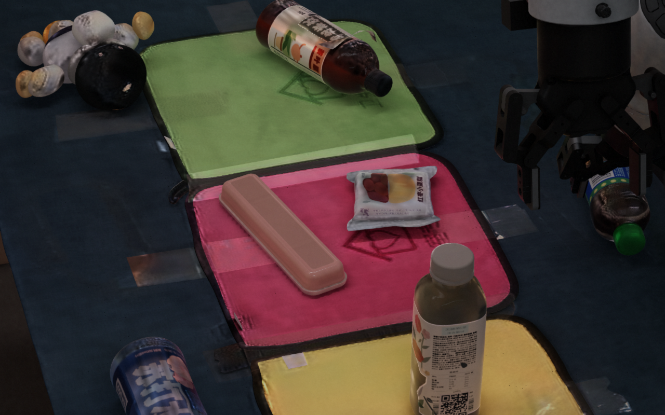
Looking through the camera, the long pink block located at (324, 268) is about 6.7 feet away.
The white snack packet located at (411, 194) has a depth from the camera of 7.1 feet.
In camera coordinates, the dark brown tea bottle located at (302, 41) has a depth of 7.7 feet.
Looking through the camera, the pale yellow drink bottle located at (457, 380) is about 6.1 feet away.
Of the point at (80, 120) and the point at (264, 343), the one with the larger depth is the point at (80, 120).
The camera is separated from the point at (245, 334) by 6.6 feet.
